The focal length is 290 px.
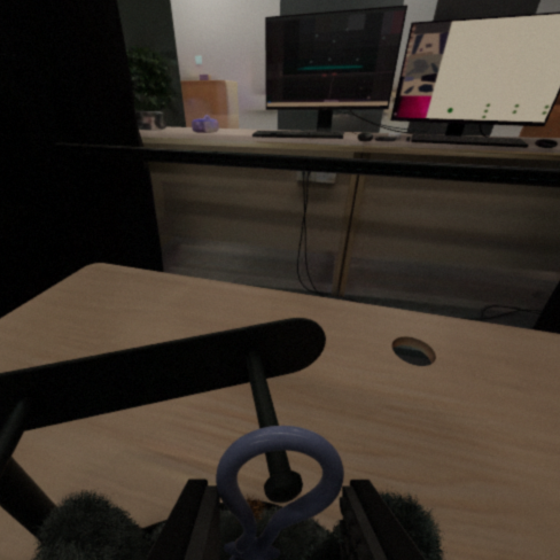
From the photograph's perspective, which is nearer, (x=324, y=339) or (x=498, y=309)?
(x=324, y=339)

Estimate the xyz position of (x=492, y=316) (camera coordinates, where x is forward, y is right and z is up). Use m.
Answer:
(1.523, 1.032, -0.194)

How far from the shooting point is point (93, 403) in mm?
88

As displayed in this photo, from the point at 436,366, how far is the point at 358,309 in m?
0.125

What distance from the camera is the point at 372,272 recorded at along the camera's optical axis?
1.859 metres

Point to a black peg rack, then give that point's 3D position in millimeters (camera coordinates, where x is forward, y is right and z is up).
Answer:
(5, 417), at (81, -83, -42)

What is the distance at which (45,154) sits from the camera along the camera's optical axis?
1.097m

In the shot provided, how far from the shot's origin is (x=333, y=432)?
0.273 m

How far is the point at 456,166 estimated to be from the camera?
89.2 cm

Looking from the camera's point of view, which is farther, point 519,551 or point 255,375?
point 519,551

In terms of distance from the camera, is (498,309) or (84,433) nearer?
(84,433)

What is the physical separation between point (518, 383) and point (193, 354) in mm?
385

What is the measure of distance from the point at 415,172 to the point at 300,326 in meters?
0.969

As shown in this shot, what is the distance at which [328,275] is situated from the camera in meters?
1.806

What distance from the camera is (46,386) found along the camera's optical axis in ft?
0.262

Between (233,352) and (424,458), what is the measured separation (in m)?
0.252

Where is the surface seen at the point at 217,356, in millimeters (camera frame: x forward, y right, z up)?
(91, -21, -25)

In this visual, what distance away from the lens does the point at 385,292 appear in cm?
167.5
